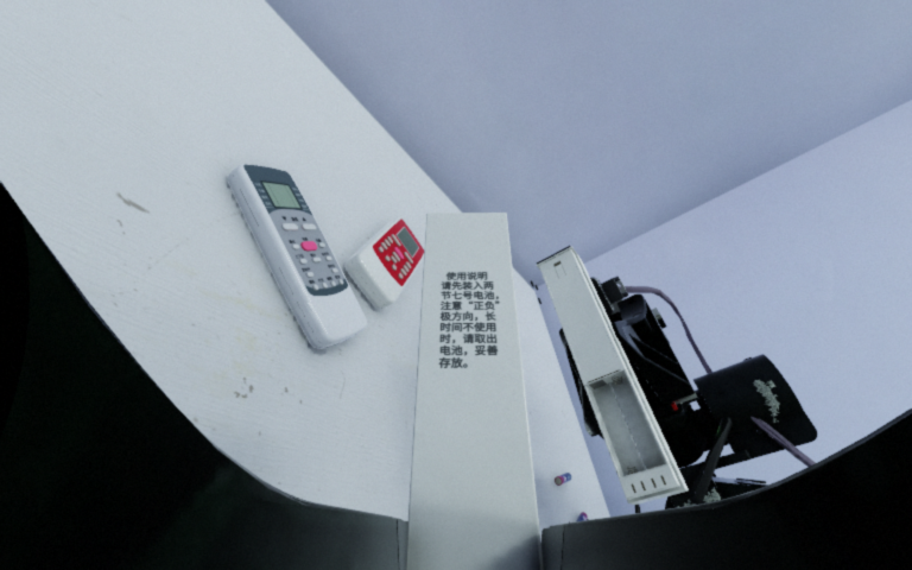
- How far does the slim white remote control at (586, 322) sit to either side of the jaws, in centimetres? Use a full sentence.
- The left-right offset of the slim white remote control at (586, 322) with respect to the end effector is 7.4 centimeters right.
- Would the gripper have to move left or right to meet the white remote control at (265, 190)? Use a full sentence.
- The white remote control at (265, 190) is positioned to the gripper's left.
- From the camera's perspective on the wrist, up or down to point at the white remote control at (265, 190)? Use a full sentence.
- As shown by the wrist cam, the gripper reaches the white remote control at (265, 190) in aim by moving up.
